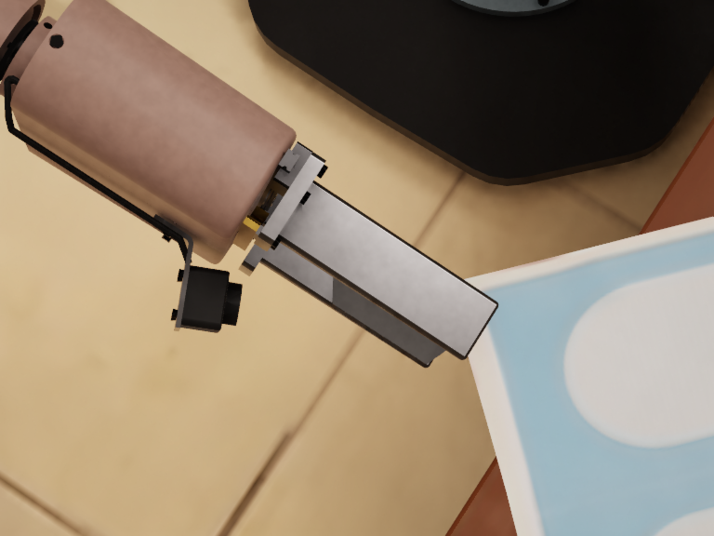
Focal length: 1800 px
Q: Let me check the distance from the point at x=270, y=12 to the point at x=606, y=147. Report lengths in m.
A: 0.31
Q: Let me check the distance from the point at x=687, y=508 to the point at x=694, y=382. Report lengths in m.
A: 0.05
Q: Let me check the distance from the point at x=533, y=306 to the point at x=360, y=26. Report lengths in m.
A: 0.82
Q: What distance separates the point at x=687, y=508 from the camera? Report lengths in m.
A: 0.75
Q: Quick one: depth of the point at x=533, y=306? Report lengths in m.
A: 0.77
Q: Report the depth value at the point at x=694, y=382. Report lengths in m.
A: 0.76
